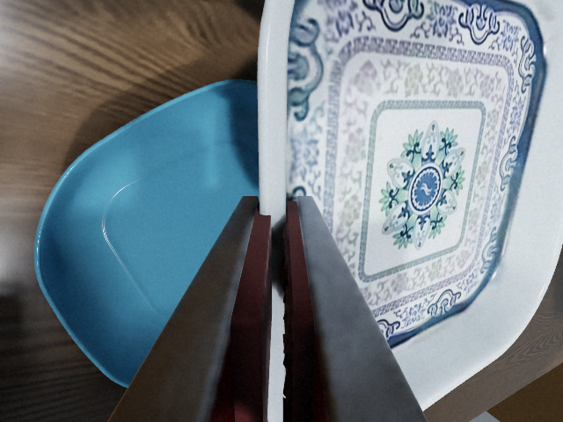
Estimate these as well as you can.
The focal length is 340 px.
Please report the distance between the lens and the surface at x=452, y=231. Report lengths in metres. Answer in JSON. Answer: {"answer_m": 0.136}
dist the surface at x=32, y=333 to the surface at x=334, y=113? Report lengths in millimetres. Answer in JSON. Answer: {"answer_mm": 157}
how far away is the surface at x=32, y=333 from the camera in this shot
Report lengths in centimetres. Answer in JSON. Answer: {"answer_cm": 15.0}
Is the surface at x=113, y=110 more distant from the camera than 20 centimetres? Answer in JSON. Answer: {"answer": false}
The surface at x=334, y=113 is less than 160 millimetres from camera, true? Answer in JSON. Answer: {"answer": true}
